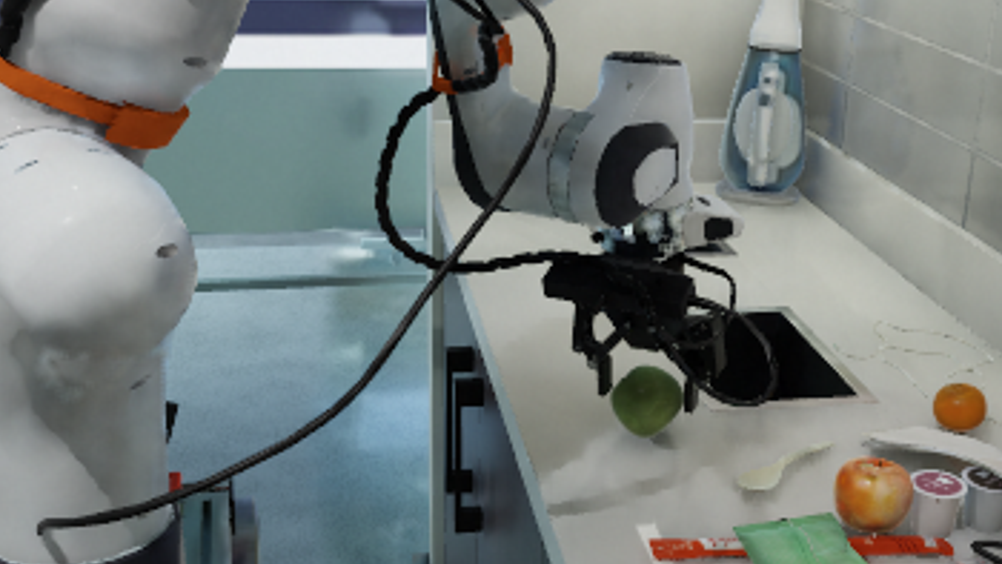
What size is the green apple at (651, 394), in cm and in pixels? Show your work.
Actual span ~ 6.8 cm
Edge pixels: (621, 424), (671, 375)
Span in the image = sqrt((671 - 621)**2 + (424 - 375)**2) = 70 px
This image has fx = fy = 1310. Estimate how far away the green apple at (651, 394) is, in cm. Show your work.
Depth = focal length * actual span / span in the image = 1310 * 6.8 / 70 = 127.3 cm
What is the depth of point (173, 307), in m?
0.69
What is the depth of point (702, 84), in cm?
215.8
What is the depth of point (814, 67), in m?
2.11
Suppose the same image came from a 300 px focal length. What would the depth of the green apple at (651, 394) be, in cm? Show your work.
Depth = focal length * actual span / span in the image = 300 * 6.8 / 70 = 29.1 cm
